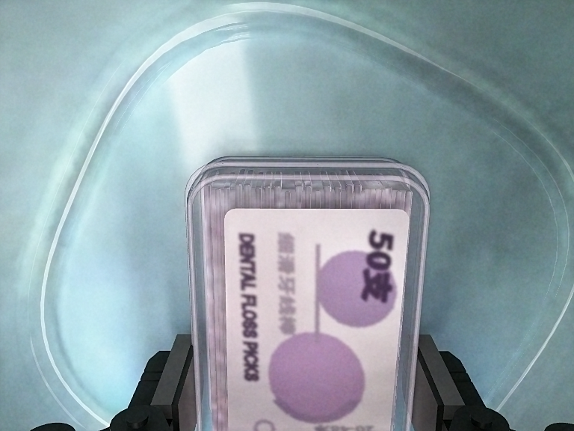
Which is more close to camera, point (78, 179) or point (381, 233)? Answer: point (381, 233)
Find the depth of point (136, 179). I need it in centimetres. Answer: 16.5
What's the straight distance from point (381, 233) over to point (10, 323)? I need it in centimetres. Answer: 12.0
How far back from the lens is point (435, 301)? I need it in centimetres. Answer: 17.6
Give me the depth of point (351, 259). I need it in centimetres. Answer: 14.2
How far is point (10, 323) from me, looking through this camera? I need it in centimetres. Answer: 17.5
